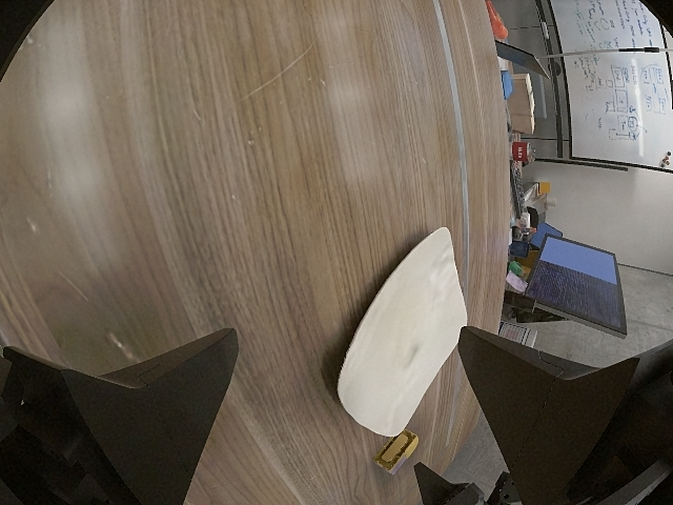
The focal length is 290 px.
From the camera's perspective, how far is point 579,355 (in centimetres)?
98.6

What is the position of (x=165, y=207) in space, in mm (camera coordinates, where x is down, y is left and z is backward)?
(-23, 88, -133)

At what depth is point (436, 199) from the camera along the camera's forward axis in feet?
1.038

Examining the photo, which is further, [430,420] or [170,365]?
[430,420]

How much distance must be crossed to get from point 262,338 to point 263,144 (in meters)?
0.125

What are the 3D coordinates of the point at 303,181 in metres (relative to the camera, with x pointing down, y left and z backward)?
(-0.047, 0.022, -0.190)

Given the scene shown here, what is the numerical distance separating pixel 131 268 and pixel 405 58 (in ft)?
0.948

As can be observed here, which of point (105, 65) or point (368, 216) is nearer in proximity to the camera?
point (105, 65)

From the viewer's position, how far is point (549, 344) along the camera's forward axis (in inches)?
44.01

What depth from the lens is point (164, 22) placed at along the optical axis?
10.5 centimetres

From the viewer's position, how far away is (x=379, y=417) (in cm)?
28.9

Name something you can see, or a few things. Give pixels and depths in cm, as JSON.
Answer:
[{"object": "white plate", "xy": [417, 309], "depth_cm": 31.7}]

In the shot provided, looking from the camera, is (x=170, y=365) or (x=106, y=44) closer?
(x=170, y=365)

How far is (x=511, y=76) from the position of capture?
84.9cm

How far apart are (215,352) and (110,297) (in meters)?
0.085

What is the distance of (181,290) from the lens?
146 millimetres

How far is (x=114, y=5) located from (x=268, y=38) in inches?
3.91

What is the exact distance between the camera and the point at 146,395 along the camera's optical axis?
51 millimetres
